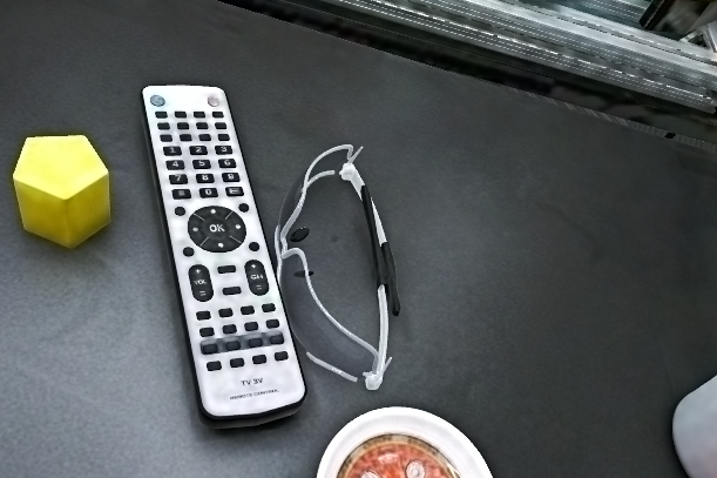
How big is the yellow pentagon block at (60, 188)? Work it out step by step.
True span: about 5.3 cm
Opposite edges: (58, 136), (64, 246)
Apparent span = sqrt((64 - 58)^2 + (246 - 136)^2) = 110 px
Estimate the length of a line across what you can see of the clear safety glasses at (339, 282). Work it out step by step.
True span: about 12.3 cm
Opposite edges: (307, 165), (368, 389)
Apparent span = sqrt((368 - 307)^2 + (389 - 165)^2) = 232 px
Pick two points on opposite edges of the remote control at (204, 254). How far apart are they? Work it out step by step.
True span: about 5.0 cm
Opposite edges: (169, 261), (267, 243)
Apparent span = sqrt((267 - 169)^2 + (261 - 243)^2) = 100 px
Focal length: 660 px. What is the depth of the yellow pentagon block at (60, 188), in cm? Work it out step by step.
Depth = focal length * true span / apparent span = 660 * 5.3 / 110 = 31.8 cm
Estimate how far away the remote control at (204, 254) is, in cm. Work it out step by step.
Depth = focal length * true span / apparent span = 660 * 5.0 / 100 = 33.0 cm
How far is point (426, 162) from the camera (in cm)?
43.8
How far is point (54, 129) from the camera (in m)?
0.37
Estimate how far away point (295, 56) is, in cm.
45.8
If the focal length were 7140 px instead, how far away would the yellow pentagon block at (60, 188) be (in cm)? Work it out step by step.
Depth = focal length * true span / apparent span = 7140 * 5.3 / 110 = 344.0 cm
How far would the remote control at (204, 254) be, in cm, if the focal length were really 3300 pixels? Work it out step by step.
Depth = focal length * true span / apparent span = 3300 * 5.0 / 100 = 165.0 cm
